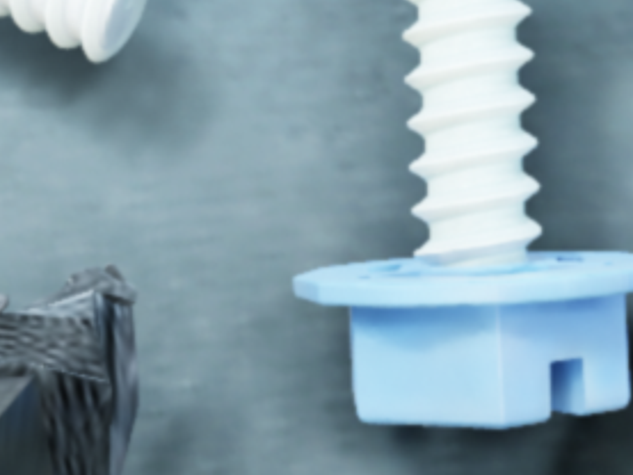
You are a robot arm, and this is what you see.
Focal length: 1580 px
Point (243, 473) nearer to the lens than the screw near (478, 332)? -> no
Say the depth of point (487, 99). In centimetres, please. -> Estimated at 13.9 cm.
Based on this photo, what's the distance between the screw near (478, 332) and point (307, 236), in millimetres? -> About 36 mm, straight-line.
